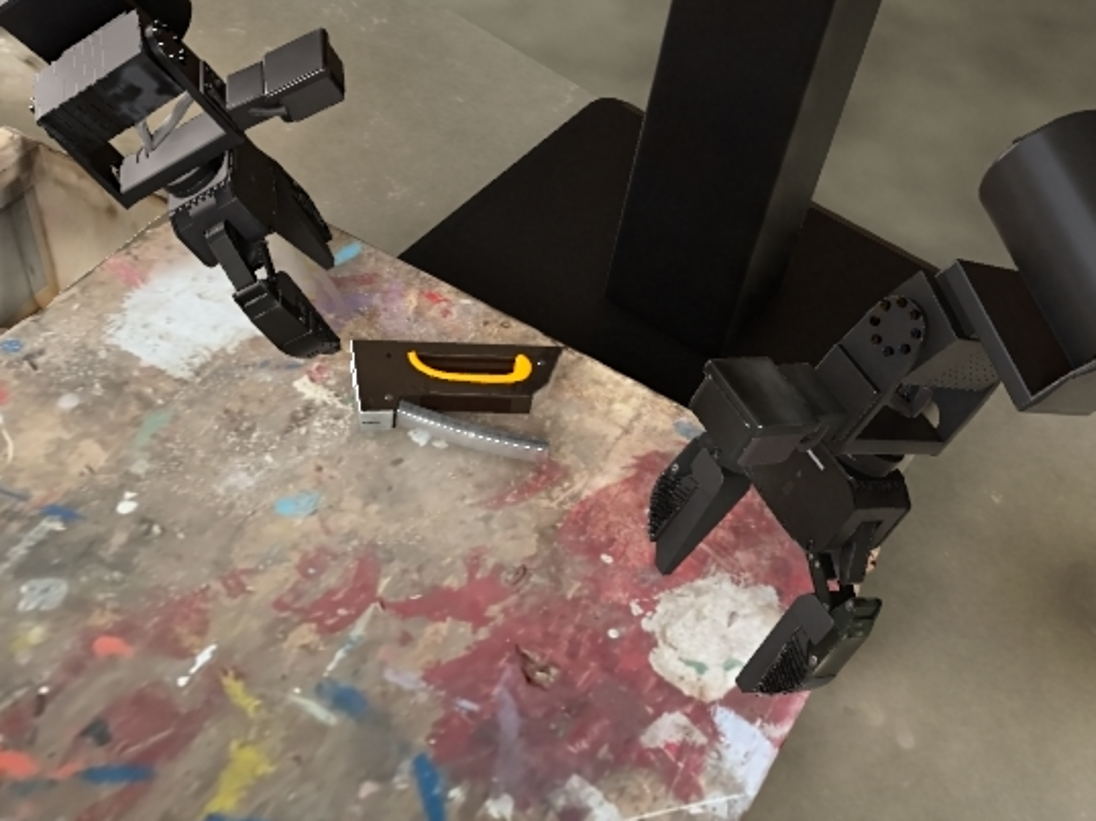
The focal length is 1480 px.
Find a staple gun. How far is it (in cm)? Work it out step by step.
Position in the image: (424, 377)
Edge pixels: (350, 379), (541, 403)
Apparent size = sqrt((541 - 350)^2 + (403 - 379)^2) = 193 px
Real size: about 15.1 cm
Distance from the camera = focal length * real size / apparent size = 1480 * 15.1 / 193 = 115.8 cm
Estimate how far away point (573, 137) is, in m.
1.796
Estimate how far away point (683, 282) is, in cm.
153.8
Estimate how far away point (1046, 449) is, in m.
1.921
